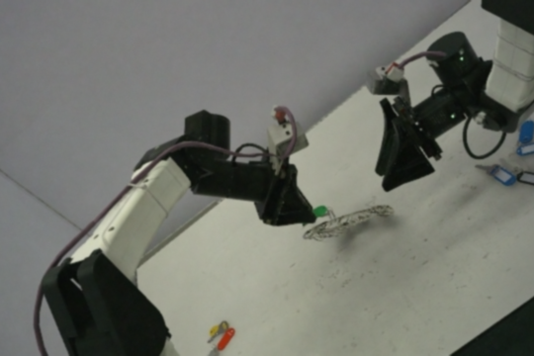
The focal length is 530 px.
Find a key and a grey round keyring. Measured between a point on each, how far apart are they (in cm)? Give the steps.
Key: at (505, 179), depth ≈ 87.2 cm
Grey round keyring: at (373, 211), depth ≈ 88.6 cm
Difference in the image plane ≈ 22.1 cm
Depth difference = 88.6 - 87.2 = 1.4 cm
Straight-line distance = √(difference in the image plane² + depth difference²) = √(22.1² + 1.4²) = 22.1 cm
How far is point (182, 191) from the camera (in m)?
0.69
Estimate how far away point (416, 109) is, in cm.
77.6
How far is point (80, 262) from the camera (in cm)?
57.0
